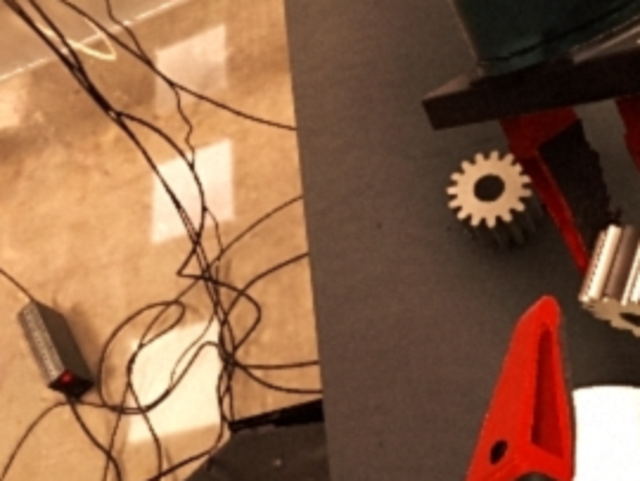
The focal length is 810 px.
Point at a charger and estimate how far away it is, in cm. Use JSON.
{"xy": [67, 356], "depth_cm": 160.8}
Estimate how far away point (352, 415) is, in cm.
39.8
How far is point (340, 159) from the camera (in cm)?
48.0
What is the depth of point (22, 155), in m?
2.109
